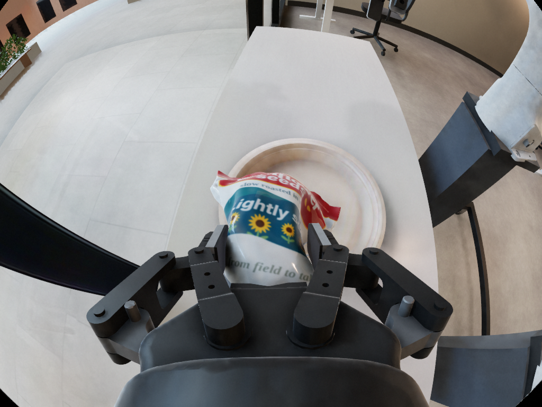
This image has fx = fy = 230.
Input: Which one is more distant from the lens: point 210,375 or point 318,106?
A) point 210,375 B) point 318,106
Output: B) point 318,106
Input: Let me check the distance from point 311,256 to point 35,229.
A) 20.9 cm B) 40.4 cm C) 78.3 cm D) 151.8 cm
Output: A) 20.9 cm
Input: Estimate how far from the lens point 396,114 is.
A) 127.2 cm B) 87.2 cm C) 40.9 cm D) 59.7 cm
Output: C) 40.9 cm
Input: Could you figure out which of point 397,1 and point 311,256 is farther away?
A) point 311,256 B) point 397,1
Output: B) point 397,1
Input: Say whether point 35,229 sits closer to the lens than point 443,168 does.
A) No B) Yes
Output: B) Yes
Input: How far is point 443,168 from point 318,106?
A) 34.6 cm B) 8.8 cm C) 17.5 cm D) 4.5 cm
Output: A) 34.6 cm
